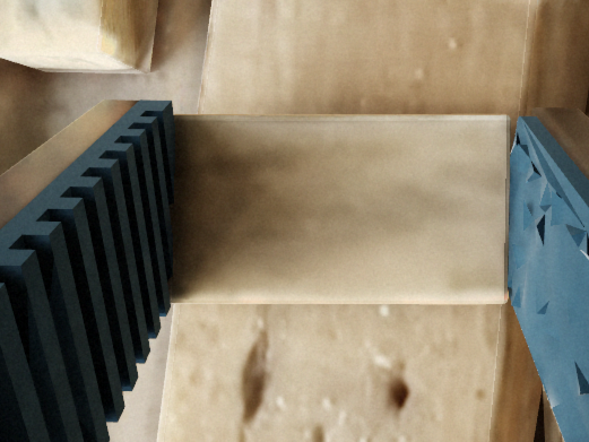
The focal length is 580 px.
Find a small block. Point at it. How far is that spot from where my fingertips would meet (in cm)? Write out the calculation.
Where the fingertips would meet: at (339, 189), depth ≈ 7.7 cm
Small block: at (421, 198), depth ≈ 7.3 cm
Forward = object depth - fingertip depth = 7.3 - 7.7 = -0.4 cm
Right of the fingertips ≈ 1.0 cm
Down from the fingertips ≈ 0.1 cm
Straight-line distance = √(forward² + right² + down²) = √((-0.4)² + 1.0² + 0.1²) = 1.1 cm
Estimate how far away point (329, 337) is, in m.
0.10
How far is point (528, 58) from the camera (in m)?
0.10
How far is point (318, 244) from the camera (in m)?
0.07
